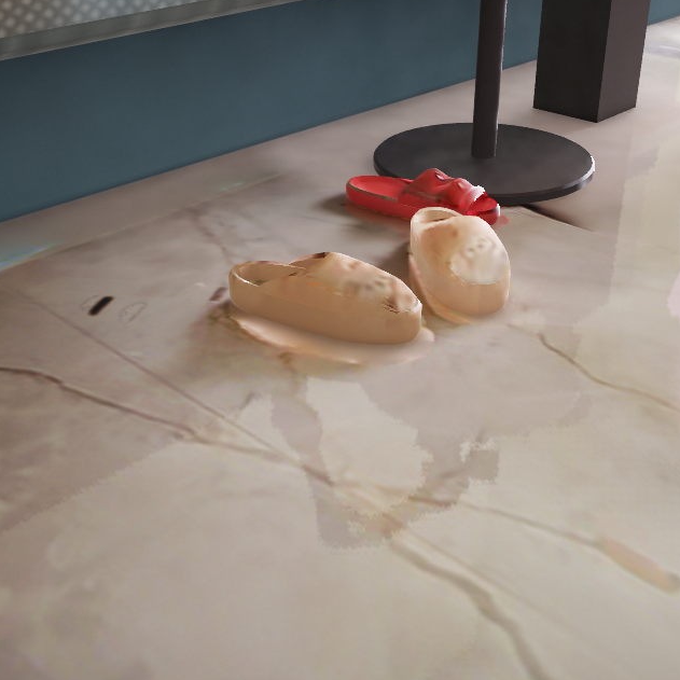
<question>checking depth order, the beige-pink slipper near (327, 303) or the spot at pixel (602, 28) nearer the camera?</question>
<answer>the beige-pink slipper near (327, 303)</answer>
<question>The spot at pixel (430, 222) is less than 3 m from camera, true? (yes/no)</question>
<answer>yes</answer>
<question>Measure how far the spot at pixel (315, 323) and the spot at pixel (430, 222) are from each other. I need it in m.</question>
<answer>about 0.23 m</answer>
